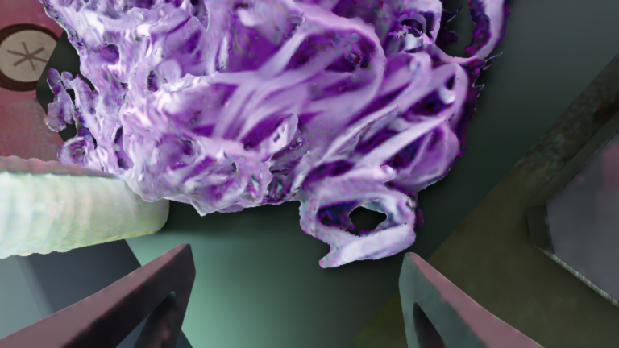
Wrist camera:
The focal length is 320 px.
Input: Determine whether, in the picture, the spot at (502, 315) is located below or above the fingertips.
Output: The spot at (502, 315) appears below the fingertips in the picture.
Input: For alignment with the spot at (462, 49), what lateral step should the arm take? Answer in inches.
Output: Relative to the jaws, the side-to-side position of the spot at (462, 49) is 4 inches to the right.
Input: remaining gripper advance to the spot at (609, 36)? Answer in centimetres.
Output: The remaining forward travel before the fingers are even with the spot at (609, 36) is 10 centimetres.
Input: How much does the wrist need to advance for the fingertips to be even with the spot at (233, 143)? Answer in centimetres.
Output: The approach-axis offset between the TCP and the spot at (233, 143) is 10 centimetres.
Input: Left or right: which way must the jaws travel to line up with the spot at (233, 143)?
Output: The side of the gripper that the spot at (233, 143) is on is the left.
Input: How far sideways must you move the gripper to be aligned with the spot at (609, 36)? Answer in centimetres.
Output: The lateral offset of the spot at (609, 36) from the gripper fingertips is 15 centimetres to the right.
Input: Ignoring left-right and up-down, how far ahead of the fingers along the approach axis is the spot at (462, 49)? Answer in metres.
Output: The approach-axis offset between the TCP and the spot at (462, 49) is 0.13 metres.
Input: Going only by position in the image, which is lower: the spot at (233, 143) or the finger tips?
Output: The finger tips are lower in the image.
